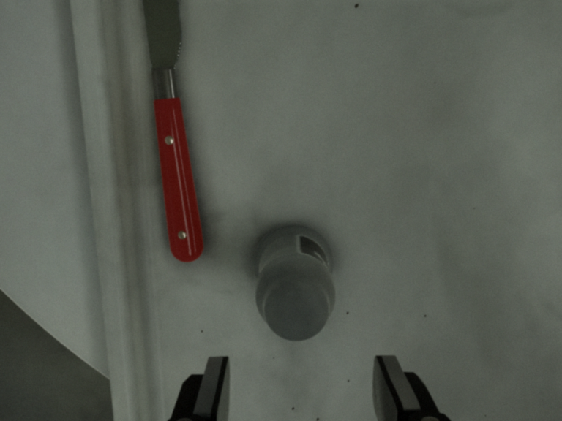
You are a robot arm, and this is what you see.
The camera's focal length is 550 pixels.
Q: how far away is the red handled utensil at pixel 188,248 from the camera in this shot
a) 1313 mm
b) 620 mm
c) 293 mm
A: c)
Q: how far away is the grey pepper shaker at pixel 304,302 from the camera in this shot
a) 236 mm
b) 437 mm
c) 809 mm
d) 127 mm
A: a)
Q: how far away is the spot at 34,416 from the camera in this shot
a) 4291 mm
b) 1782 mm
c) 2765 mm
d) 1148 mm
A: d)
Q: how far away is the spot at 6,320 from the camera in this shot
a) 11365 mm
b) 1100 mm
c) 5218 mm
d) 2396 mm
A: b)
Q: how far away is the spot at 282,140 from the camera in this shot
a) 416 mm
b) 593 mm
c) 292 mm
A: c)
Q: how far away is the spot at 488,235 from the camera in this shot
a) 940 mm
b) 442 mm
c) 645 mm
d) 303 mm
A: d)
